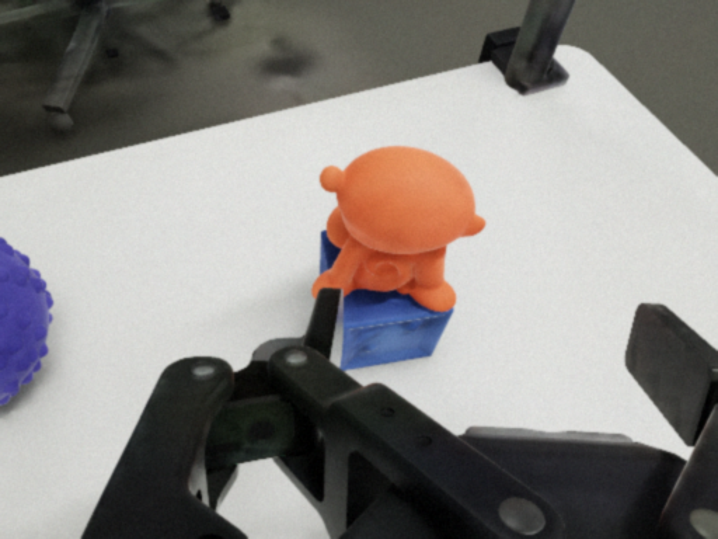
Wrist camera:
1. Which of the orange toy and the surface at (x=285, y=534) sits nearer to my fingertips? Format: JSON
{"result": "orange toy"}
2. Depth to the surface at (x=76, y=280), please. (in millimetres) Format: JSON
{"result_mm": 295}
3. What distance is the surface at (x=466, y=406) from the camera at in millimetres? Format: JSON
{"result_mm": 272}
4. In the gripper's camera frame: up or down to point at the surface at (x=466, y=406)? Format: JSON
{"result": "down"}
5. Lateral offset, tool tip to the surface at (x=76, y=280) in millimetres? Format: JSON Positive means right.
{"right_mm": -201}
